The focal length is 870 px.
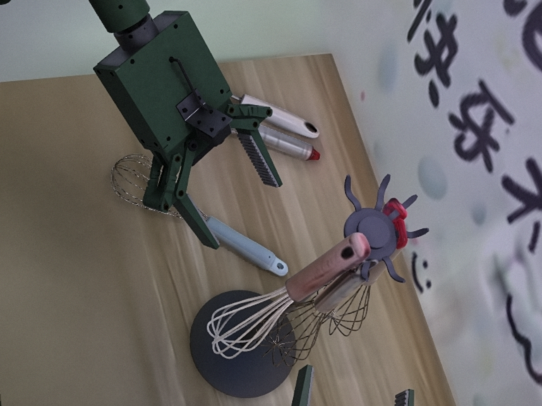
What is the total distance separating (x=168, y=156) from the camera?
80.7cm

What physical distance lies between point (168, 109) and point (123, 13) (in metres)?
0.095

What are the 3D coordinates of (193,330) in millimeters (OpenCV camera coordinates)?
(-99, 162, 1107)

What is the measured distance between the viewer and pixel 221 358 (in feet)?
3.605

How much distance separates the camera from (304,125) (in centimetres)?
126.6

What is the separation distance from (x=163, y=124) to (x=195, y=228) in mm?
119

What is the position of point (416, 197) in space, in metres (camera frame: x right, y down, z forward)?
(0.133, -0.005, 0.799)

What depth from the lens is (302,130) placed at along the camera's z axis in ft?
4.154

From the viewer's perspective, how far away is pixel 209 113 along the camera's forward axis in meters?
0.801

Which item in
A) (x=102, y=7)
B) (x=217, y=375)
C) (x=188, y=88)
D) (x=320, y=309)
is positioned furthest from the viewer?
(x=217, y=375)

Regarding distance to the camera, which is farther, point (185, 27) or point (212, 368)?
point (212, 368)

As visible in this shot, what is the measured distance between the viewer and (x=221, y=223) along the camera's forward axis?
1154 millimetres

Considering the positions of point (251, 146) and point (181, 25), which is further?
point (251, 146)

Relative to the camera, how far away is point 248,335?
107.6 cm

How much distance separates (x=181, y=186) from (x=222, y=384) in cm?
36.5

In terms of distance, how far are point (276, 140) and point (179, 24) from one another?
0.469 meters

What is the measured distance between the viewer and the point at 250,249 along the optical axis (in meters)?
1.156
